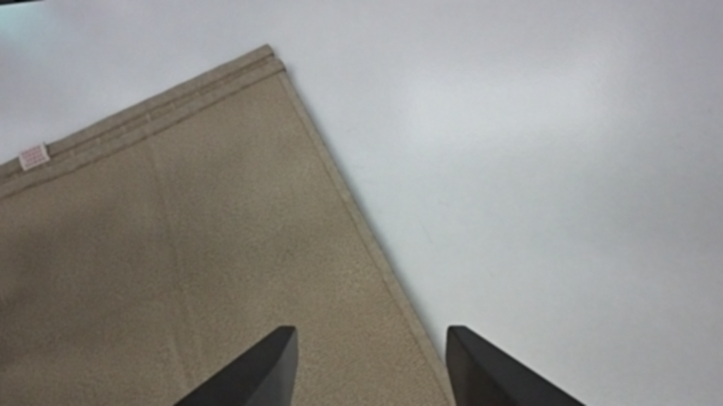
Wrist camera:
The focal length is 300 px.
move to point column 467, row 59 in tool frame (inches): 4.2 right / 5.3 up / 10.6 forward
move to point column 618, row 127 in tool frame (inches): 8.9 right / 2.4 up / 8.4 forward
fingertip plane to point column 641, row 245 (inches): 6.2
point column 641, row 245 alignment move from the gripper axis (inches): 8.5 right / 1.2 down
